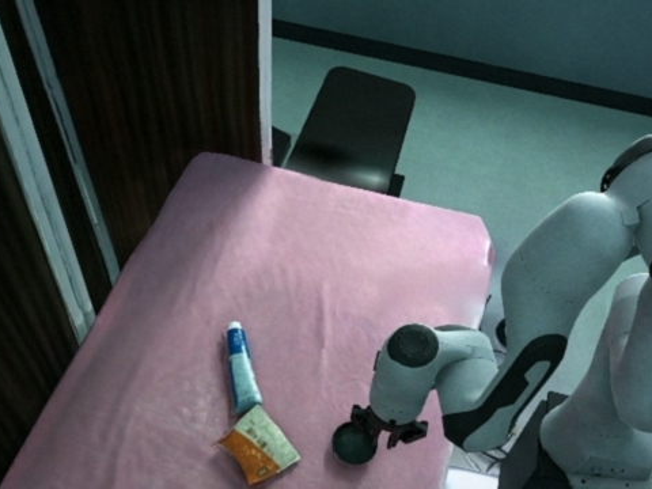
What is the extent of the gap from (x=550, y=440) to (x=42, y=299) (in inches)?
37.03

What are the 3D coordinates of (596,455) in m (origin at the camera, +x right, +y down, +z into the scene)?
(0.460, 0.359, 1.307)

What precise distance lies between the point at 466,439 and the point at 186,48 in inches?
43.60

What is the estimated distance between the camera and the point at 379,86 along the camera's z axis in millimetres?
2400

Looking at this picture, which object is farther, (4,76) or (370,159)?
(370,159)

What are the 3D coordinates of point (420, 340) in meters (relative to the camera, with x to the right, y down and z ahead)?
(0.132, 0.134, 1.083)

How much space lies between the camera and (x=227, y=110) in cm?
192.1

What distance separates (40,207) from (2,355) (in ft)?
0.84

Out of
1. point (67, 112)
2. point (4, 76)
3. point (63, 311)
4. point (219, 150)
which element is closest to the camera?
point (4, 76)

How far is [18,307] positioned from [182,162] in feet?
2.56

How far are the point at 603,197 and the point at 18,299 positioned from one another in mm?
945

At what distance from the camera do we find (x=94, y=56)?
5.643 ft

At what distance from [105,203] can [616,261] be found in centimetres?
148.3

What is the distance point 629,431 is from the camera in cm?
128.1

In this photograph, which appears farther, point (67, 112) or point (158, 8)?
point (67, 112)

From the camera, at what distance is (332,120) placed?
7.529 ft

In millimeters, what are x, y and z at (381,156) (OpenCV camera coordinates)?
(157, -250, 2217)

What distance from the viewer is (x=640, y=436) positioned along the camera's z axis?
1.32m

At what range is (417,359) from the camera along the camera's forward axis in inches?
42.21

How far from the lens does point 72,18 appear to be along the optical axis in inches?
64.59

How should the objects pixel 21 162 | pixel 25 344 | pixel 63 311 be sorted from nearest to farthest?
1. pixel 21 162
2. pixel 25 344
3. pixel 63 311

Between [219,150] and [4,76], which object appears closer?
[4,76]

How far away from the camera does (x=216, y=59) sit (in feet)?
5.88
